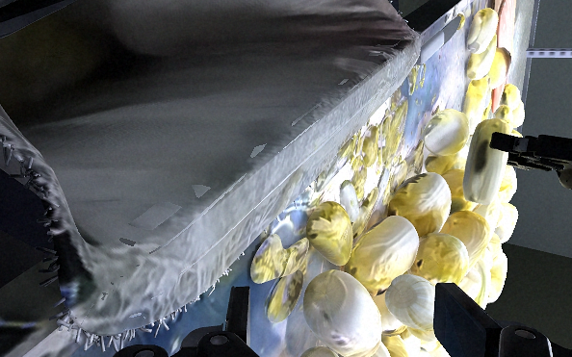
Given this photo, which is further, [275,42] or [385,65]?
[275,42]

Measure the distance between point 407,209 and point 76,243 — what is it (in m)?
0.487

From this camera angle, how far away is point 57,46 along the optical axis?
61.6 centimetres

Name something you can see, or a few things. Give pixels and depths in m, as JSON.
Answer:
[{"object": "whitish rounded cylinder", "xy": [478, 190], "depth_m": 0.545}, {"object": "ribbed oblong vegetable", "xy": [408, 295], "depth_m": 0.479}]

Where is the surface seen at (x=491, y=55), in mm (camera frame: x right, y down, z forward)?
(443, -266, 898)

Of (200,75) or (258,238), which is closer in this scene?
(258,238)

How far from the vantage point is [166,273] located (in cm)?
24.3

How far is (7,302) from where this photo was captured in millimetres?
217

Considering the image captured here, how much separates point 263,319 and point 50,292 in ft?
0.704

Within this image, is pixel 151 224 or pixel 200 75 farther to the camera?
pixel 200 75

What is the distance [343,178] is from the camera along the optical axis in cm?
48.5

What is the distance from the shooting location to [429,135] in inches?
27.63

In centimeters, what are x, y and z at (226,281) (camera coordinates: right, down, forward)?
(-4.8, 8.3, 33.6)

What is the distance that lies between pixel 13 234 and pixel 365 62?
677mm

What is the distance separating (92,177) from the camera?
31.3 centimetres

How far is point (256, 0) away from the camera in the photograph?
1.849 feet

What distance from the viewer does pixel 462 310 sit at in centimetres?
13.7

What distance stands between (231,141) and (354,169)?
0.214 meters
